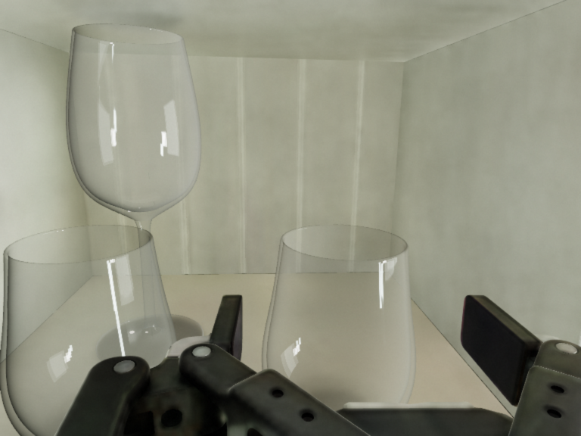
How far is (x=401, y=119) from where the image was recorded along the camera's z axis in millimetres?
446

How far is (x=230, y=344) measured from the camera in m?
0.116

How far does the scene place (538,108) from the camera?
0.751 ft

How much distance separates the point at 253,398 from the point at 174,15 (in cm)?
24.5

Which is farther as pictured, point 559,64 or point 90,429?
point 559,64

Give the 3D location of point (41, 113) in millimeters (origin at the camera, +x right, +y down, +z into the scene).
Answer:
(-219, -92, 357)

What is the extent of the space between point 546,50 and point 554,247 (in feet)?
0.352

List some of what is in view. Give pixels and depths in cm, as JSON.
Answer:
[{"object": "clear wine glass", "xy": [135, 166], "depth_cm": 25.7}]

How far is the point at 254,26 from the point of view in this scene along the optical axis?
0.280m

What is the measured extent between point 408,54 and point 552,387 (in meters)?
0.358

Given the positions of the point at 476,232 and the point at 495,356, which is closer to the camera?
the point at 495,356

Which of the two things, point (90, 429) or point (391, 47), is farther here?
point (391, 47)

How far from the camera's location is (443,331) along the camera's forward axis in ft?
1.141

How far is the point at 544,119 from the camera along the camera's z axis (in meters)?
0.224

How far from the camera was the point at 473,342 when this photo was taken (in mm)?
149

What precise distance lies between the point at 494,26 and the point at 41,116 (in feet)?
1.200

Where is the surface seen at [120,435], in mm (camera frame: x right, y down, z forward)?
(-35, 44, 83)

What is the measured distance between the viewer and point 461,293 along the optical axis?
0.317 meters
